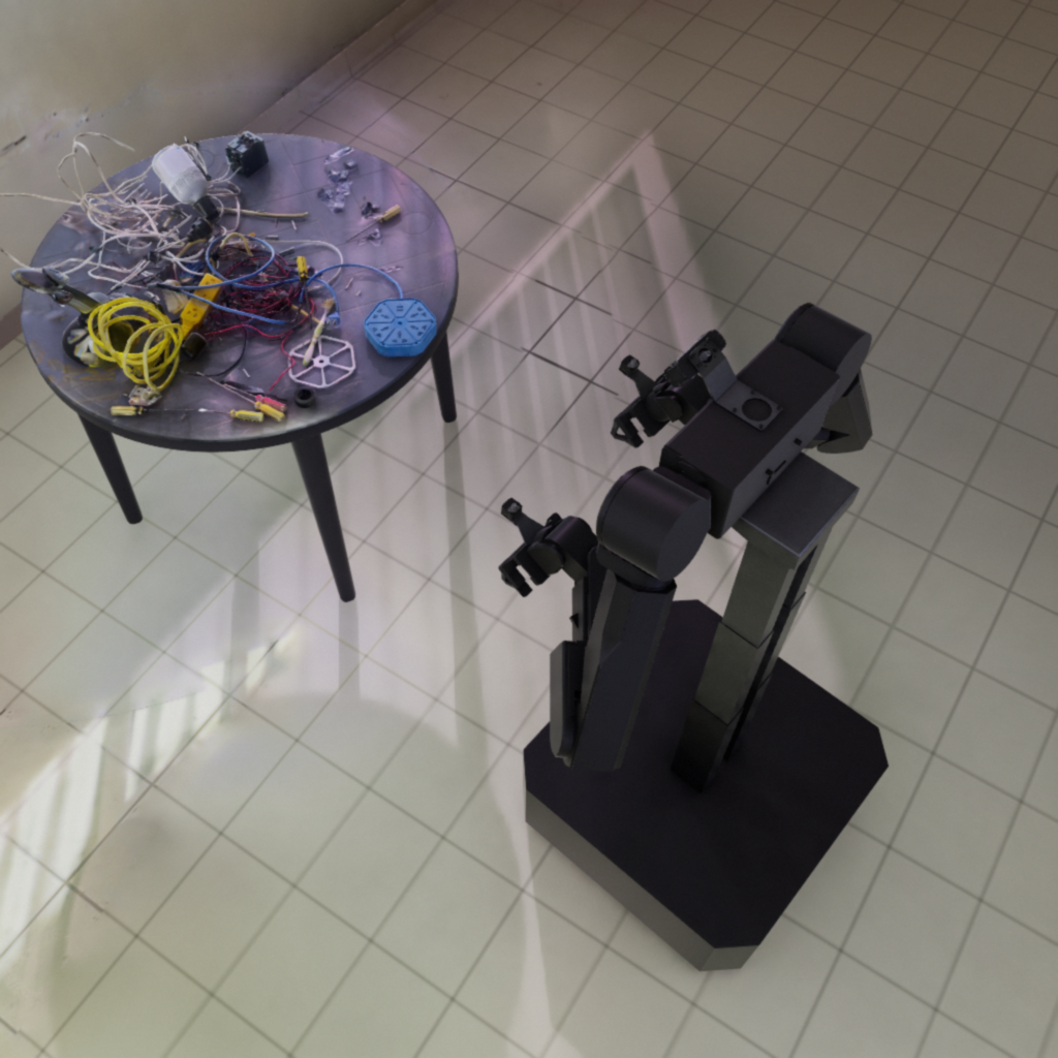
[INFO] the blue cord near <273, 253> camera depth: 2.38 metres
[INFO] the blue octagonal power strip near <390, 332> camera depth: 2.27 metres
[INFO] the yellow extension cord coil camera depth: 2.11 metres
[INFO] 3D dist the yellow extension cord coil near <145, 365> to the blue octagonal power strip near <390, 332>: 0.49 metres
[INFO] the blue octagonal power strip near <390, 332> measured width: 0.15 metres
